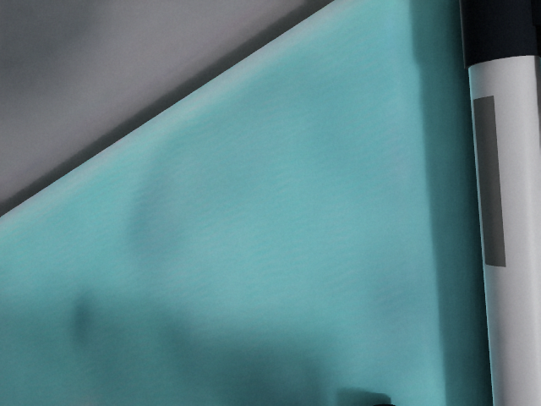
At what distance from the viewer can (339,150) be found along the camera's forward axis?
3.79 inches

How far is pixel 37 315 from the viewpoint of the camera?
0.384ft

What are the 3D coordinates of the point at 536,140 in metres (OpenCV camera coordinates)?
(0.038, -0.009, 0.078)

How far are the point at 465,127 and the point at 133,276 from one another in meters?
0.07

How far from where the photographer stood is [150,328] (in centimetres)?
11.0

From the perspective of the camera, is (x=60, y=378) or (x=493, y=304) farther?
(x=60, y=378)

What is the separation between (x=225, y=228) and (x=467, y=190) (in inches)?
1.72

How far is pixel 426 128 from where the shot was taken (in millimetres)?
92

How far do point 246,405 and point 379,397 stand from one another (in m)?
0.03

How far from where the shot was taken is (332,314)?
99 mm

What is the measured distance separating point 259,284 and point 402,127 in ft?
0.13

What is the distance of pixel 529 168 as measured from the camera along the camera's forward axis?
0.256 feet

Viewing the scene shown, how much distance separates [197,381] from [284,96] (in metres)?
0.06

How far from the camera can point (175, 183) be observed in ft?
0.35

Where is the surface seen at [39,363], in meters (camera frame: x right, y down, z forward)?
(-0.050, 0.035, 0.118)

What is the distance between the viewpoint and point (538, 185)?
7.8 cm

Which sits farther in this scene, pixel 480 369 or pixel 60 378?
pixel 60 378

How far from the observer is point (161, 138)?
105 mm

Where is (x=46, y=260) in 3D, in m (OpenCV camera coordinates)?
(-0.047, 0.012, 0.115)

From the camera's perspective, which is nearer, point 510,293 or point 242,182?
point 510,293
